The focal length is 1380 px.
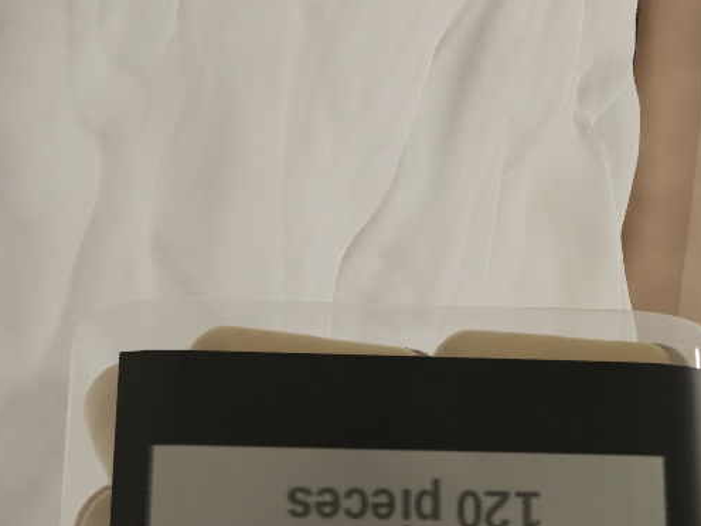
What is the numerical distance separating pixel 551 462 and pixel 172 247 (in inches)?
7.66

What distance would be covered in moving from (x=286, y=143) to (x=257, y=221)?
0.122 ft

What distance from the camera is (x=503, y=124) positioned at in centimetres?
52.4

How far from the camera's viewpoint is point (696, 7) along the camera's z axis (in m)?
1.081

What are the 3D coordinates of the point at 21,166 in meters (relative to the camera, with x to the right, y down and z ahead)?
(-0.057, -0.016, 0.241)

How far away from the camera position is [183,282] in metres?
0.311

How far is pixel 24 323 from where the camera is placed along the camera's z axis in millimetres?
248

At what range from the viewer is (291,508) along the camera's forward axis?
12.1cm

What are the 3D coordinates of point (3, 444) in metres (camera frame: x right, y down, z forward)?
(-0.062, 0.032, 0.246)

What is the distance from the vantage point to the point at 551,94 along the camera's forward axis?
566 millimetres

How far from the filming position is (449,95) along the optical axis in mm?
506

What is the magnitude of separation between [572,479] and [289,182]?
10.05 inches

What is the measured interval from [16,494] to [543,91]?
0.356 meters

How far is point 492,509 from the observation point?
122mm

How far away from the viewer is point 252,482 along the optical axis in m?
0.122

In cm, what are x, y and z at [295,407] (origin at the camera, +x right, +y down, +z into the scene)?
(-0.5, 1.3, 12.4)
